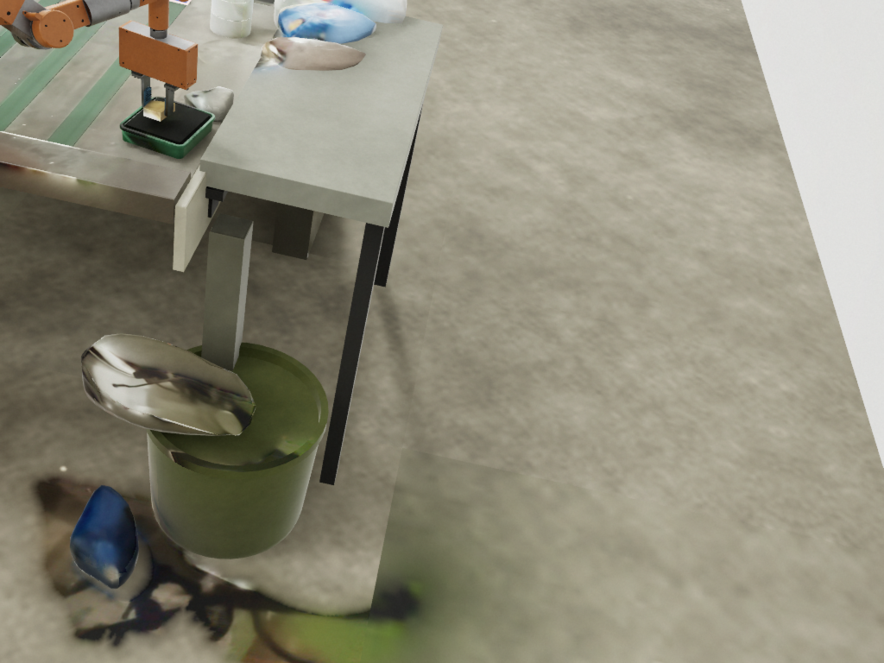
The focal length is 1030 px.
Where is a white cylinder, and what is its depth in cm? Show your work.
Position in the image: (218, 23)
Opposite edges: (209, 21), (251, 29)
Size in pixels = √((251 - 209)² + (29 - 21)²) = 43 px
True size ≈ 10.6 cm
Depth = focal length · true size / size in pixels = 1030 · 10.6 / 43 = 253.9 cm
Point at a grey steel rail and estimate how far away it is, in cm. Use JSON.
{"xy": [60, 168], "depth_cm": 207.2}
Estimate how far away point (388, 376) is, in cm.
313.1
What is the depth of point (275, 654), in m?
2.352
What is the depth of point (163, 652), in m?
2.303
